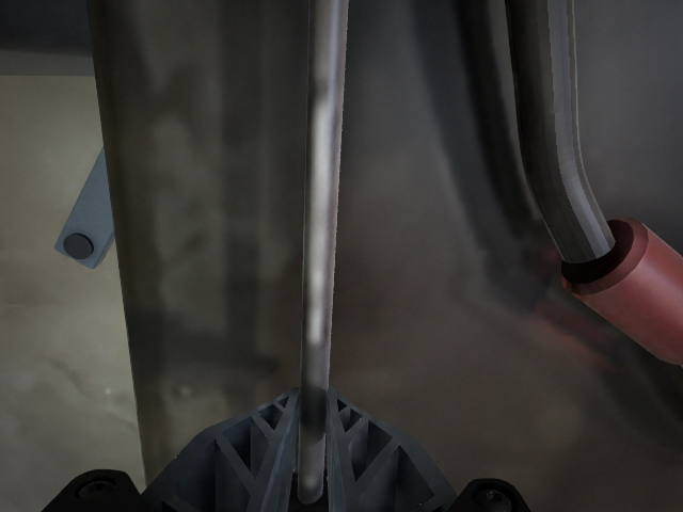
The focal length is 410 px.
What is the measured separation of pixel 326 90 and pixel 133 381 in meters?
0.112

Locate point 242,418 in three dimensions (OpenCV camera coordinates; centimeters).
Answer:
(-2.1, 3.4, 8.7)

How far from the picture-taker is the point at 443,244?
0.389 ft

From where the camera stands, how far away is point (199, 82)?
10.0cm

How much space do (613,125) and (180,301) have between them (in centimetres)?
12.8

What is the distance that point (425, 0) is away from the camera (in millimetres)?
94

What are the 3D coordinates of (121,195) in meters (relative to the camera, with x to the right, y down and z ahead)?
(-0.059, -0.016, 0.111)

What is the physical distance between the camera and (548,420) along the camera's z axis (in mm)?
146

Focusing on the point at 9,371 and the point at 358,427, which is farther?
the point at 9,371

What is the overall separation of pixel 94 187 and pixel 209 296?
2.756 feet

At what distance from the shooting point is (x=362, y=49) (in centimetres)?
9.8

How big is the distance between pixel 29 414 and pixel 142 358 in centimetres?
145.5

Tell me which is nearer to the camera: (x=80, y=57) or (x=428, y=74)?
(x=428, y=74)

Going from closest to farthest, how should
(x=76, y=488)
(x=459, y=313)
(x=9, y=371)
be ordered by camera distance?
1. (x=76, y=488)
2. (x=459, y=313)
3. (x=9, y=371)

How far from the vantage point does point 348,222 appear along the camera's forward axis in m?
0.115

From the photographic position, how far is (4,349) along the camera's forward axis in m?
1.130

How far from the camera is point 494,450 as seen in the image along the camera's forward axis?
151 millimetres
